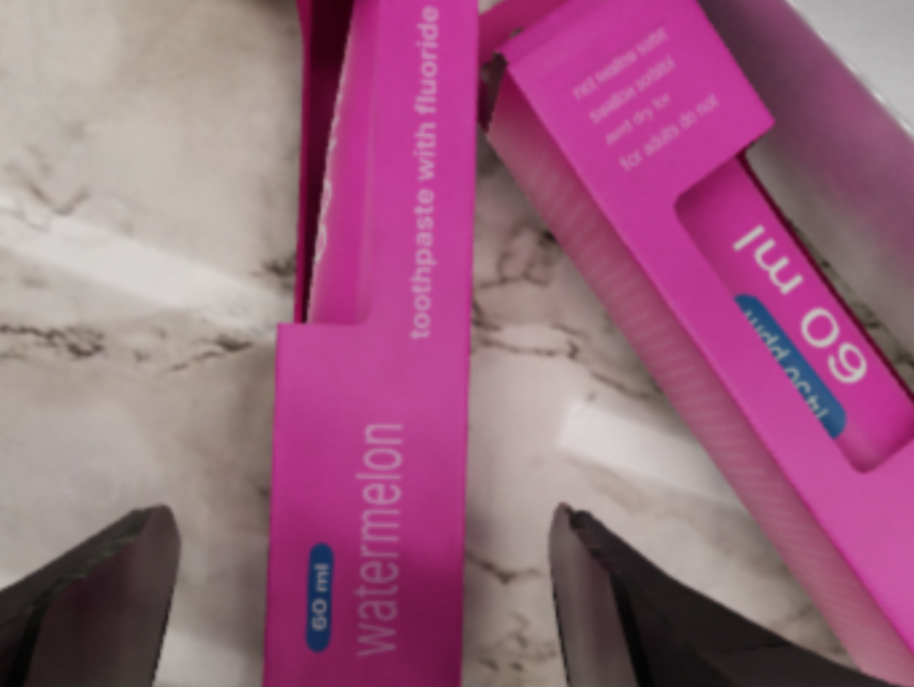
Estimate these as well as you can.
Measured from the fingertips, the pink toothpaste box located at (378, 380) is 2 cm away.
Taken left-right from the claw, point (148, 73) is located 5 cm to the left.
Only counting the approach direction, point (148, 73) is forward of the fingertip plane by 9 cm.
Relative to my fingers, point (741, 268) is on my right.
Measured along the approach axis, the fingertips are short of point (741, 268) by 4 cm.
